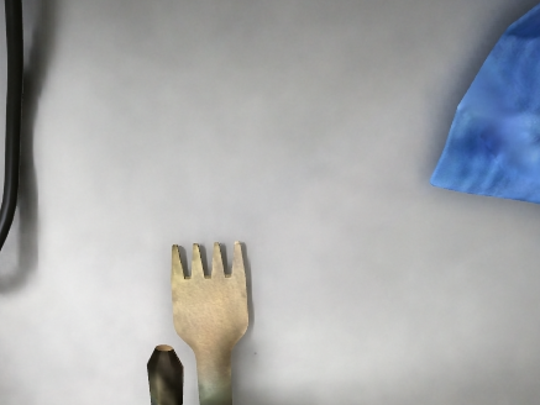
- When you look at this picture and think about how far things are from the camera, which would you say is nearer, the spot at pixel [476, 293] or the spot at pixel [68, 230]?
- The spot at pixel [68, 230].
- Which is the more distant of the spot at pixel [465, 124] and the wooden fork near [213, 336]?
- The wooden fork near [213, 336].
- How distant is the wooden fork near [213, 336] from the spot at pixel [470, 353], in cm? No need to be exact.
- About 10 cm.
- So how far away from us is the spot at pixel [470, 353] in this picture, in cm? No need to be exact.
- About 23 cm.
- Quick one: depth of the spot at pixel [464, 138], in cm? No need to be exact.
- About 18 cm.
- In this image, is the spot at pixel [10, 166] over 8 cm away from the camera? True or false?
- True.
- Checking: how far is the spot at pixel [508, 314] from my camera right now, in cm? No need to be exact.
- About 22 cm.
